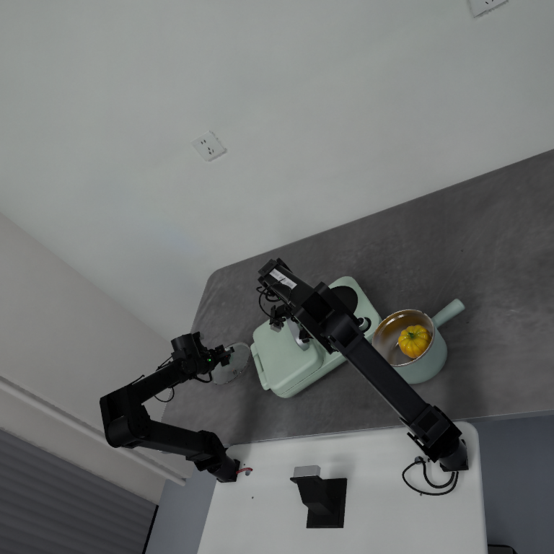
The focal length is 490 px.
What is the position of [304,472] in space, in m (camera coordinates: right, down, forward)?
(0.058, 0.423, 1.057)

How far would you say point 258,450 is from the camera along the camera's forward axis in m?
1.32

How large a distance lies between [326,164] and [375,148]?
16.2 centimetres

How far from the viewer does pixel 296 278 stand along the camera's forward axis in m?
1.02

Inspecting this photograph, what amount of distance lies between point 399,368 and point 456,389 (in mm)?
132

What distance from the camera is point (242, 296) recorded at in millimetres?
1813

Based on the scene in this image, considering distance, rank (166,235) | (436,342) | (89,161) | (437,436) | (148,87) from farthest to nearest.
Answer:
(166,235), (89,161), (148,87), (436,342), (437,436)

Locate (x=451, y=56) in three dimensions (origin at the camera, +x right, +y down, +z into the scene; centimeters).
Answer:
(44.6, -56.1, 124.6)

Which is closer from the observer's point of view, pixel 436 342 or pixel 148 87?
pixel 436 342

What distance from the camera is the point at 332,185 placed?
5.297ft

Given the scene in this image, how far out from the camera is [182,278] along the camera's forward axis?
6.936 ft

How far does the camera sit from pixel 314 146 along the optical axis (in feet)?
4.95

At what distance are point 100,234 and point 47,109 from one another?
55.8cm

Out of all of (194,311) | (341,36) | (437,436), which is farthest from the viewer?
(194,311)

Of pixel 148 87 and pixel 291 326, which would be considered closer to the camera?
pixel 291 326

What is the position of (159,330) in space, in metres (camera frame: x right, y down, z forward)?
(-0.591, 0.267, 2.467)

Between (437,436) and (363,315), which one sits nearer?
(437,436)

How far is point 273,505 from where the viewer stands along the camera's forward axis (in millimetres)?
1181

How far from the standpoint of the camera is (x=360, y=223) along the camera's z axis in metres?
1.68

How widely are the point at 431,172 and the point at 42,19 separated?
1.20 metres

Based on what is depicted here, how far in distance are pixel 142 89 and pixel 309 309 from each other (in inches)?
36.55

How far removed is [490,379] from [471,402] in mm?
65

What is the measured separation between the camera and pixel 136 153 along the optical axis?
1.64m
